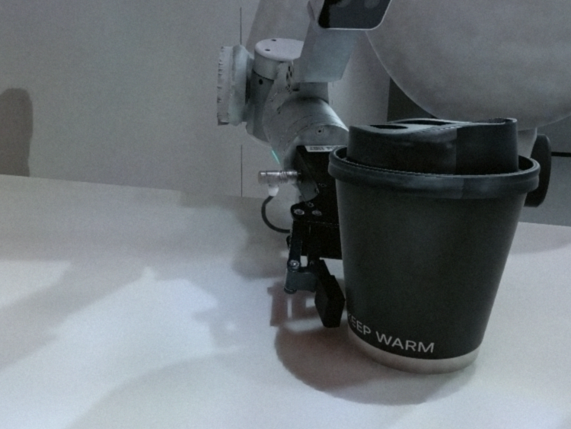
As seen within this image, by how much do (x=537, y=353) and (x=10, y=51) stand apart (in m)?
0.700

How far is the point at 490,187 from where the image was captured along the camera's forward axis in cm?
18.6

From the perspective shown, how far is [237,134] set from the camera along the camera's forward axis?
1431mm

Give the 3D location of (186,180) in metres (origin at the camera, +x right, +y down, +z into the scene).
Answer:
(-0.227, -0.079, 1.170)

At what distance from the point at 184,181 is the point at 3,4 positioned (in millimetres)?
561

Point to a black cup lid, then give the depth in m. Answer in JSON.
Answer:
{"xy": [381, 160], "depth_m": 0.202}

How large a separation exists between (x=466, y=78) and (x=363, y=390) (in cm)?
51.0

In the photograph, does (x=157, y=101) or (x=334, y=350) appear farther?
(x=157, y=101)

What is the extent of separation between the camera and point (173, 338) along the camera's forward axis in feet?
0.815

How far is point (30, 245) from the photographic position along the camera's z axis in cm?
36.9

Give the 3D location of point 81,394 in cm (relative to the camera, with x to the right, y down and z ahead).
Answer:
(-8.3, 7.3, 20.6)

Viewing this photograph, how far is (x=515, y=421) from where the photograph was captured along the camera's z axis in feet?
0.637

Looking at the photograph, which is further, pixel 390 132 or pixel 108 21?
pixel 108 21

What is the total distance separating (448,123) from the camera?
0.245m

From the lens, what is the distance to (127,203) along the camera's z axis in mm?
480

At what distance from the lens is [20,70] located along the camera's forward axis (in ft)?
2.248

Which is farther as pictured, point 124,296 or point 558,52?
point 558,52

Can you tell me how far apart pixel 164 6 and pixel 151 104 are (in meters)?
0.199
